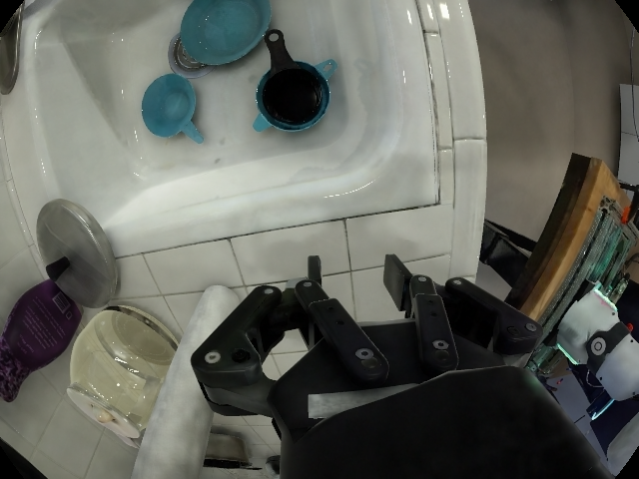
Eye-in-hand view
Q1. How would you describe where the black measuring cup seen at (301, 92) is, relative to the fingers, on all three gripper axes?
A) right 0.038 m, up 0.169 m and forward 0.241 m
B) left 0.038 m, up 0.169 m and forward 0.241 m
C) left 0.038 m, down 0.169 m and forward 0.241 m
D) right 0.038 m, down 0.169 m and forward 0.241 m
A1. B

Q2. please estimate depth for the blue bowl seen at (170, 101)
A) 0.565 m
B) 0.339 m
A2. B

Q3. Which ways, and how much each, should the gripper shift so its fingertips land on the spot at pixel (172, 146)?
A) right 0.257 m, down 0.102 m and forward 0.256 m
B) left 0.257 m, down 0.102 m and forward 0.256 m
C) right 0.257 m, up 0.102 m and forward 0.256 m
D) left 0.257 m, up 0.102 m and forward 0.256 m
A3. D

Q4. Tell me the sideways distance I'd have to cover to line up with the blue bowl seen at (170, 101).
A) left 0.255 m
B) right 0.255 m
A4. A

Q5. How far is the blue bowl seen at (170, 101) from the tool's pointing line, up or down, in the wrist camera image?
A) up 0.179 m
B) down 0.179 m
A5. A

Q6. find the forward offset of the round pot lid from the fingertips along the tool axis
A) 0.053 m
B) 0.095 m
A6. A

